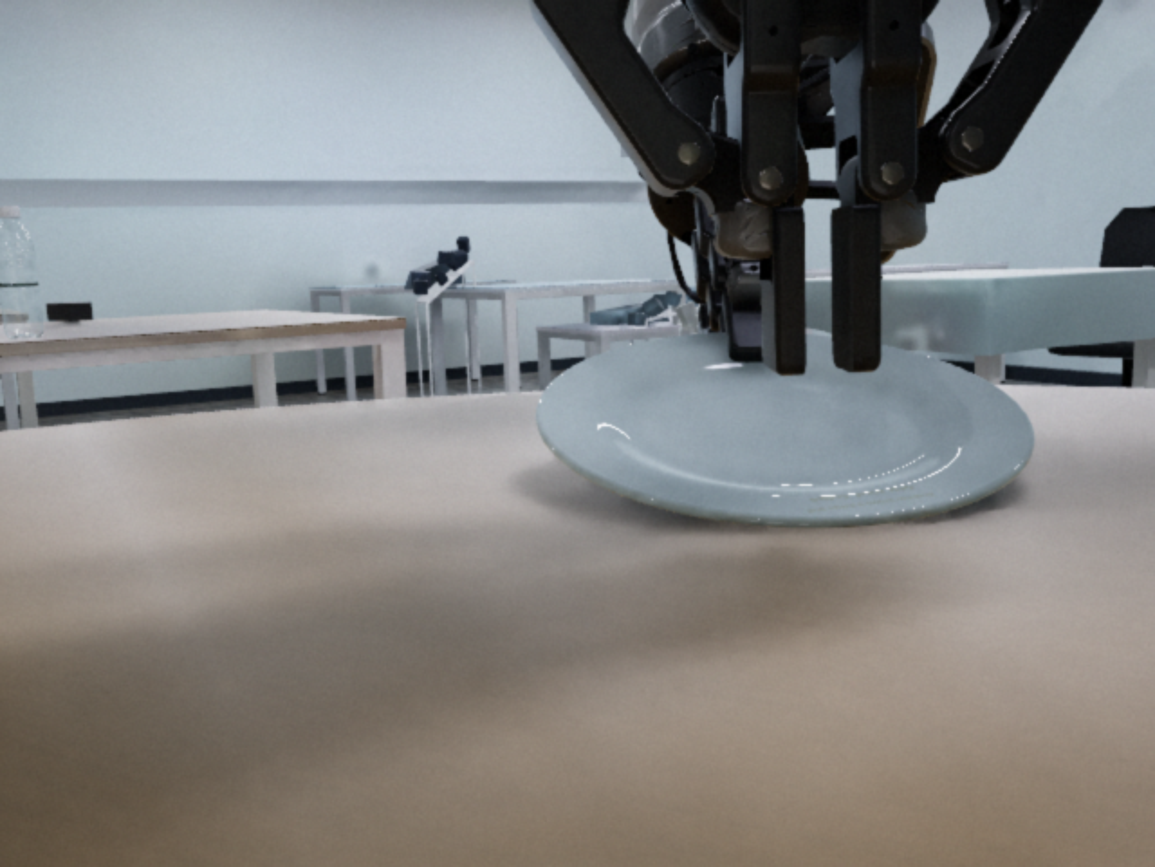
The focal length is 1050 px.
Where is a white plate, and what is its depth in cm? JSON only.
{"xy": [807, 456], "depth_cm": 32.2}
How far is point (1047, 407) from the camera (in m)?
0.47
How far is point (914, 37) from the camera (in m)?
0.22
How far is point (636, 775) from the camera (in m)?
0.14
